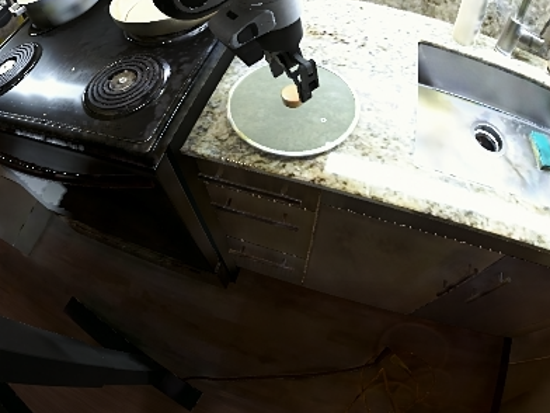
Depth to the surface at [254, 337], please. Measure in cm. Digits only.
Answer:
121.9
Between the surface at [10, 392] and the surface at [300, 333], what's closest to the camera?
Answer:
surface at [10, 392]
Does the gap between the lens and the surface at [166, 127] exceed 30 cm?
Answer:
Yes.
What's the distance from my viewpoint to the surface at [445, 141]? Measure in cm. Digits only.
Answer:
74.4
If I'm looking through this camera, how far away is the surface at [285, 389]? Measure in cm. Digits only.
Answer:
112.7
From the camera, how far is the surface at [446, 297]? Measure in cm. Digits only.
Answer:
87.1
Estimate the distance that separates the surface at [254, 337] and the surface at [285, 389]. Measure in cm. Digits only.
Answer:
22.9
